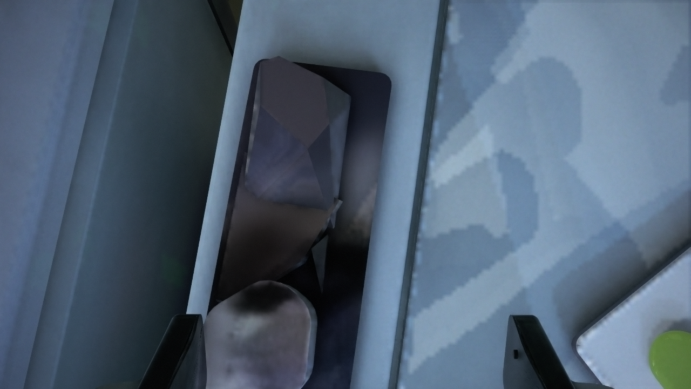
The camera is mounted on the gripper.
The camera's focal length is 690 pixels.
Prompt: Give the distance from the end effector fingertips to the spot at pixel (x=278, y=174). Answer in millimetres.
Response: Distance is 85 mm.

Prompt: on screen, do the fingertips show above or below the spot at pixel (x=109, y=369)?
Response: In the picture, the fingertips are above the spot at pixel (x=109, y=369).

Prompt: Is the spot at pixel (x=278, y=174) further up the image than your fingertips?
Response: Yes.

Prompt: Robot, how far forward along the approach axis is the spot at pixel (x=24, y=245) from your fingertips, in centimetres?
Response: 9.4 cm in the pointing direction.

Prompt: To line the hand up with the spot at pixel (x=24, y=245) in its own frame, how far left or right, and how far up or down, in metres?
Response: The gripper should go 0.133 m left and 0.016 m down.

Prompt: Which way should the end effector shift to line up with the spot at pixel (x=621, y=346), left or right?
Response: I'd say right.

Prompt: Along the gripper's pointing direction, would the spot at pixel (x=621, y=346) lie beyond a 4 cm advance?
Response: Yes.

